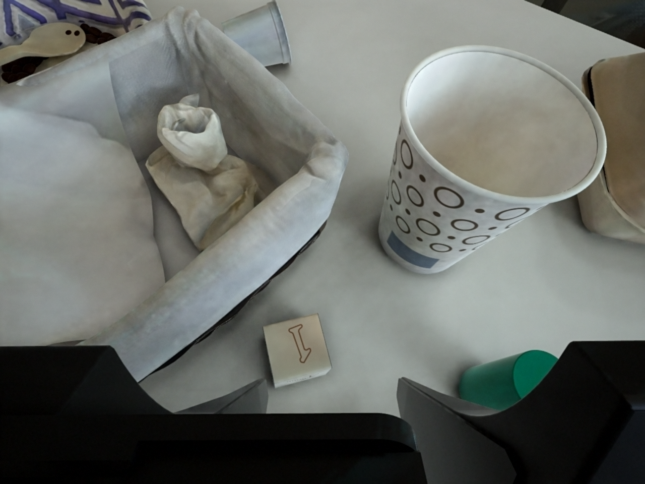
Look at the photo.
Please state the horizontal and vertical adjustment that aligns the gripper's axis with the patterned paper cup @ (461, 189). Give it in mm. Answer: right: 52 millimeters, then up: 74 millimeters
In the wrist camera image, what side-to-side and up-down translation aligns the tool tip with the beige spoon in mm? Answer: left: 232 millimeters, then up: 121 millimeters
Work out how far left or right pixel (211, 368) is from the claw. Give it in mm. Answer: left: 68 millimeters
With respect to the gripper, is the cube located on the left or on the right? Answer: left
Left or right: which way must the jaws travel to line up with pixel (270, 194)? Answer: left
Where does pixel (596, 174) sit relative to the end effector, in its frame, along all three axes in mm? Answer: right: 106 millimeters, then up: 79 millimeters, then forward: 39 millimeters
